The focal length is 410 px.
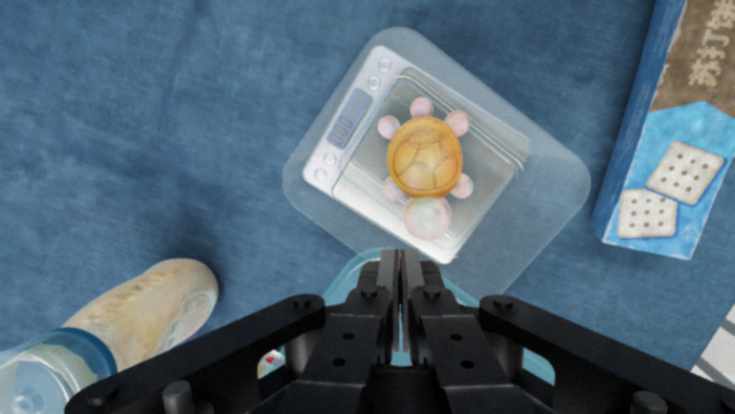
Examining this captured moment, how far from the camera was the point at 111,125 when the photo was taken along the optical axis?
29.9 centimetres

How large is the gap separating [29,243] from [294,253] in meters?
0.219

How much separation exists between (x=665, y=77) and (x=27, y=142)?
16.86 inches

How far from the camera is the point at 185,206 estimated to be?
12.13 inches

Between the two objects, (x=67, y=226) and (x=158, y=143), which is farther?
(x=67, y=226)

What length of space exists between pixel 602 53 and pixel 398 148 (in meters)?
0.147

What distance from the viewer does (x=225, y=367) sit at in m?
0.088

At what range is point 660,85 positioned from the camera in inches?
8.56

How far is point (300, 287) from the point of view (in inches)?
12.38

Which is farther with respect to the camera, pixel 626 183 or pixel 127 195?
pixel 127 195

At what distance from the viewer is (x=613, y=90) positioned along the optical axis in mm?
263

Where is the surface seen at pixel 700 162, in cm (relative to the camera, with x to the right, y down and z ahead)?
(18.5, -2.5, 22.5)

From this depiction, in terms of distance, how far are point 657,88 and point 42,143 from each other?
412 millimetres

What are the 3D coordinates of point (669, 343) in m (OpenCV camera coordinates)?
(0.221, 0.100, 0.297)

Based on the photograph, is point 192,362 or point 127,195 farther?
point 127,195

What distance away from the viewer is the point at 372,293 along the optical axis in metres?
0.112

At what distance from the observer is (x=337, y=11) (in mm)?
267
